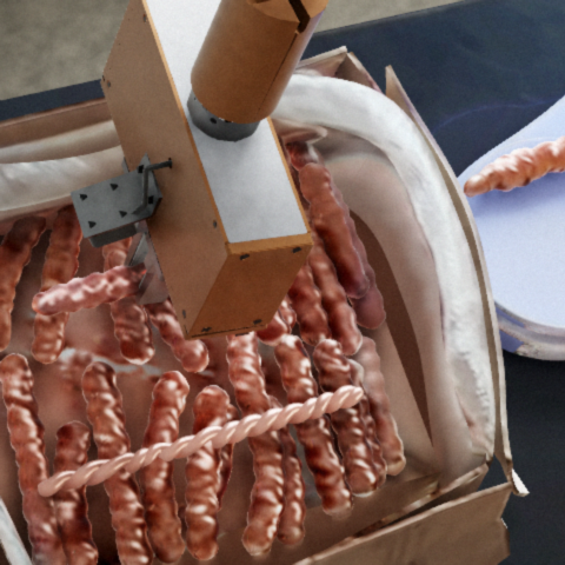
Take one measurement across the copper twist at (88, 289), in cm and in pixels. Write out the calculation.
Physical size ≈ 1.7 cm
Opposite edges: (85, 276), (94, 307)
Size in pixels = √((94 − 85)² + (307 − 276)²) = 32 px
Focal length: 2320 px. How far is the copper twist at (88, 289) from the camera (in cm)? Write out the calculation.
Distance from the camera = focal length × physical size ÷ size in pixels = 2320 × 1.7 ÷ 32 = 123.2 cm
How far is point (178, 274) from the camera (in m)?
1.123
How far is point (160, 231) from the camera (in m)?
1.137
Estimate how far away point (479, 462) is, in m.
1.218
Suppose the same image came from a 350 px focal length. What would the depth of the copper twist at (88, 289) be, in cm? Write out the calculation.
Distance from the camera = focal length × physical size ÷ size in pixels = 350 × 1.7 ÷ 32 = 18.6 cm
